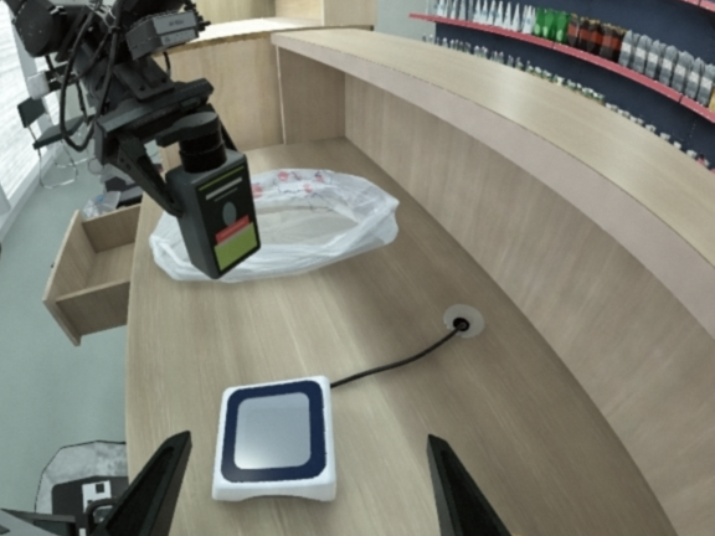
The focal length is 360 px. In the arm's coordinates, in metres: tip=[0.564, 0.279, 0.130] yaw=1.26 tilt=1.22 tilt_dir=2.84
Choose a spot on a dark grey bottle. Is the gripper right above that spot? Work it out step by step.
Dark grey bottle: at (222, 242)
Going straight down, the gripper lands at: (320, 520)
Offset right in the picture ~ -0.075 m
Offset up in the picture ~ 0.183 m
Picture right, in the arm's axes = (cos(yaw), sin(yaw)) = (cos(1.26), sin(1.26)) = (0.306, 0.952)
Picture up, in the arm's axes = (-sin(yaw), cos(yaw)) = (-0.952, 0.306)
Move = offset right * picture right + offset up * picture up = -0.075 * (0.306, 0.952) + 0.183 * (-0.952, 0.306) = (-0.197, -0.015) m
Goal = tip + move = (0.564, 0.279) + (-0.197, -0.015) = (0.367, 0.264) m
Distance to move = sqrt((-0.197)**2 + (-0.015)**2) = 0.198 m
Lined up (within 0.02 m)? 0.198 >= 0.02, so no
